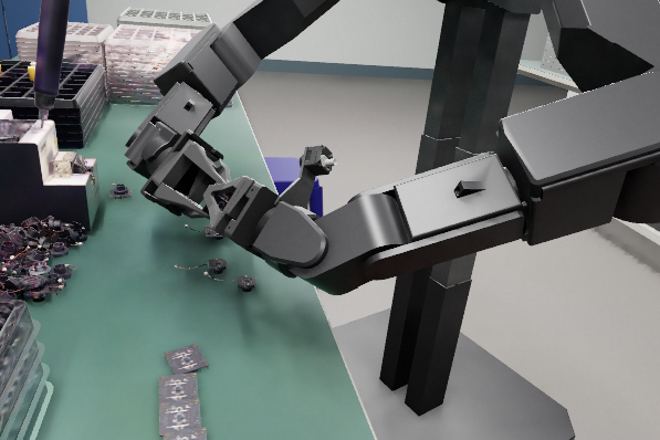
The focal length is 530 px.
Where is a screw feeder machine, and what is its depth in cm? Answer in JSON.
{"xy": [23, 167], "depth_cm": 75.6}
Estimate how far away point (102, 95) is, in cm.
145.3
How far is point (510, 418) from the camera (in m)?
1.251
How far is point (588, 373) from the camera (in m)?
1.819
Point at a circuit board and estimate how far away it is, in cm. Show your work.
Location: (186, 360)
Endpoints: (169, 365), (203, 353)
Size in the image = sqrt((203 - 169)**2 + (365 - 353)**2) = 36 px
Actual size ~ 3.8 cm
Distance from the camera = focal length * actual size / size in the image = 530 * 3.8 / 36 = 55.9 cm
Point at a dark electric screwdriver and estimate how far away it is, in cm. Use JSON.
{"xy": [48, 90], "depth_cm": 78.0}
